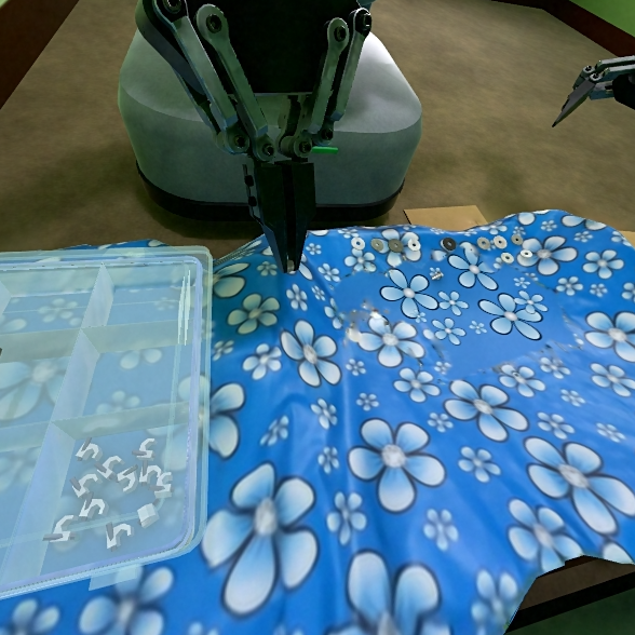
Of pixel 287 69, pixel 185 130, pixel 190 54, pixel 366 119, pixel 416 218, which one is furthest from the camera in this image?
pixel 416 218

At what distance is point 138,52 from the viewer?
1.689ft

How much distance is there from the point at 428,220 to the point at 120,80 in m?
0.698

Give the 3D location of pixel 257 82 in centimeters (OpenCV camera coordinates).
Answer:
(-2.4, -9.8, 12.1)

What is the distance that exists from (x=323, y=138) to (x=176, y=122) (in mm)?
450

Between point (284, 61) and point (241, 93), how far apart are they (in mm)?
26

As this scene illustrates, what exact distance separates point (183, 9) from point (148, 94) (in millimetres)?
500

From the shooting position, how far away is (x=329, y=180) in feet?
1.910

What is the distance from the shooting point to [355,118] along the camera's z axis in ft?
1.688

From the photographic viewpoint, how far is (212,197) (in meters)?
0.578

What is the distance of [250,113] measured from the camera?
0.395 feet

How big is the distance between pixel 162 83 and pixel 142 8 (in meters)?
0.504

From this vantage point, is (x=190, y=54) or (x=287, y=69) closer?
(x=190, y=54)

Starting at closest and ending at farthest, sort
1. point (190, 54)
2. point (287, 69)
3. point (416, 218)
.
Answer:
1. point (190, 54)
2. point (287, 69)
3. point (416, 218)

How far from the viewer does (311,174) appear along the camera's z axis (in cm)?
15.4

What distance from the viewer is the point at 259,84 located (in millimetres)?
122

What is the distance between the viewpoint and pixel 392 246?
38.2 centimetres

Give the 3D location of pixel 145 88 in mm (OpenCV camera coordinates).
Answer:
(-271, -374, 475)

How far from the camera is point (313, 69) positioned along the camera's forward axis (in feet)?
0.424

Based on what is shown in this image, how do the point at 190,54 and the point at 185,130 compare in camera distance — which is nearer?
the point at 190,54

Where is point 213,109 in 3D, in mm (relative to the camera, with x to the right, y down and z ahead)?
(-41, -85, 120)

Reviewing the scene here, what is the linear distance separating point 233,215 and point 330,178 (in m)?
0.203
